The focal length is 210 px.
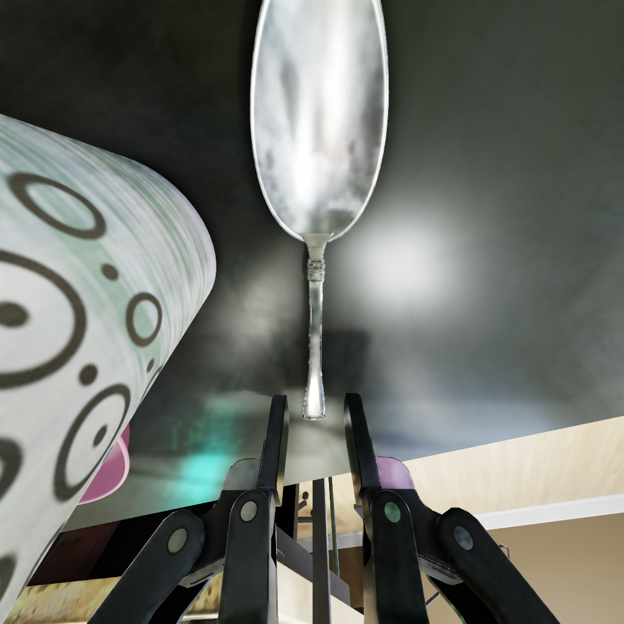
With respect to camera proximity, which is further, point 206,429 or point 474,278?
point 206,429

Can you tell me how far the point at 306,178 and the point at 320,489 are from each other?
1.217 ft

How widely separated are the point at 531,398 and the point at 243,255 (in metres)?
0.173

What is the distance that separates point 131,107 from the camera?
0.200ft

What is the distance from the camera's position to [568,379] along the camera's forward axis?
0.115m

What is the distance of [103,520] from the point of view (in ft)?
0.715

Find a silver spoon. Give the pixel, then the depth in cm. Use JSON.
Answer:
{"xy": [331, 131], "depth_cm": 6.0}

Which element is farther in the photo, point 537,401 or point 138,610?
point 537,401

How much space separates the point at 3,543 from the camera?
0.066 ft

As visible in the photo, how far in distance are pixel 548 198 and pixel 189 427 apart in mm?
206

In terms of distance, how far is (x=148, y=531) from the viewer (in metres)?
0.282

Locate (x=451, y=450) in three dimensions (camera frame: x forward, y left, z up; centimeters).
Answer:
(15.0, -9.8, -9.7)

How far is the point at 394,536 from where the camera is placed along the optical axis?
0.200ft

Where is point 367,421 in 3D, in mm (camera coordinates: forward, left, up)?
(134, -35, -69)

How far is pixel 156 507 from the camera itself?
201 mm

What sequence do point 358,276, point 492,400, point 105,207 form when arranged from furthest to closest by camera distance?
point 492,400, point 358,276, point 105,207

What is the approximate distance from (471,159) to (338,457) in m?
0.181

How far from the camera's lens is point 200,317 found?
96 mm
